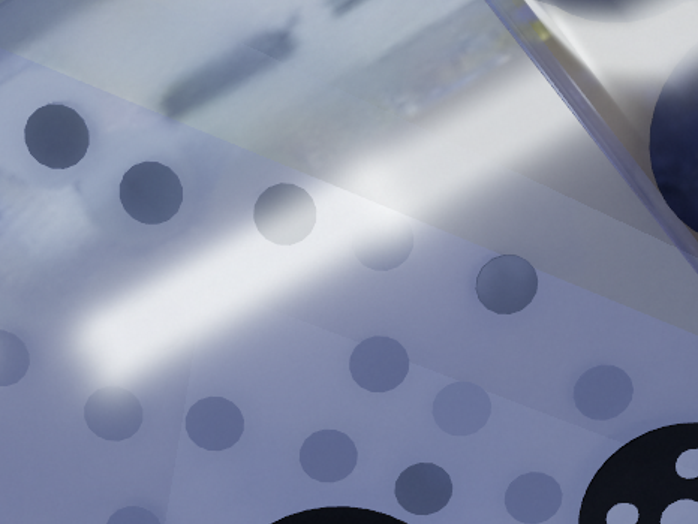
[request] If I'm looking through this camera, how far away is the spot at pixel [379, 518]? (Unit: cm) Just the number.
[reply] 12.8
[request] how much farther is the spot at pixel [649, 499] compared to the spot at pixel [372, 512]
(Unit: cm) Just the number.
[reply] 3.9
[request] Estimate how far from the lens the spot at pixel [628, 472] is. (Unit: cm) Just the number.
[reply] 16.5
[request] Estimate depth: the spot at pixel [381, 521]. (Unit: cm) Just the number.
[reply] 12.9
[request] If you measured straight from the spot at pixel [381, 521] to the spot at pixel [649, 499] with a ruler, what would you get? (Unit: cm) Just the number.
[reply] 7.2
[request] Depth to the spot at pixel [322, 509], please. (Unit: cm) Just the number.
[reply] 12.7
